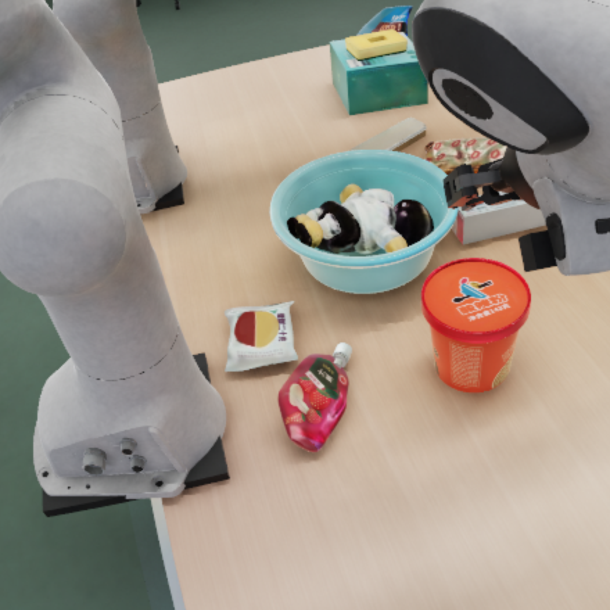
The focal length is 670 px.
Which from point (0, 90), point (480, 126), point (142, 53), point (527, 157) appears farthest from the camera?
point (142, 53)

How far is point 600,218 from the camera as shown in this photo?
0.396 meters

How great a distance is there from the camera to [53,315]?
544 mm

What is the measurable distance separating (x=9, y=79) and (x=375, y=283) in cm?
50.0

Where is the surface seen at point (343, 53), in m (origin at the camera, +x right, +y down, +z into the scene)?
(0.062, -0.463, 1.183)

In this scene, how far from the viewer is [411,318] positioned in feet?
2.652

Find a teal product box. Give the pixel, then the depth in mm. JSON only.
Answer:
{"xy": [402, 76], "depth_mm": 1147}

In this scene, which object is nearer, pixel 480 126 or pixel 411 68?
pixel 480 126

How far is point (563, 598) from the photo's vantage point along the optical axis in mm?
532

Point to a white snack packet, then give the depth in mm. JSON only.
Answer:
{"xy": [262, 345], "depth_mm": 779}

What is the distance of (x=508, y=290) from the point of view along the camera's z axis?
66.9 cm

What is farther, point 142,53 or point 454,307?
point 142,53

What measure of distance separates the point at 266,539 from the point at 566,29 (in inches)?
20.47

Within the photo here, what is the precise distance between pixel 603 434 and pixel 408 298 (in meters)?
0.297

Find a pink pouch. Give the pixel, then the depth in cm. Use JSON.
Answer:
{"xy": [304, 393], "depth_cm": 69.3}

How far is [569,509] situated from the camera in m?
0.594

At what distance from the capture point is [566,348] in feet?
2.421

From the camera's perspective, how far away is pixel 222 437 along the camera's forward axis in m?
0.716

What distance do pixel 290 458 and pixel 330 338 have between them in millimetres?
170

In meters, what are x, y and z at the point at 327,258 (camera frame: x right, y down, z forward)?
(0.026, -0.053, 0.767)
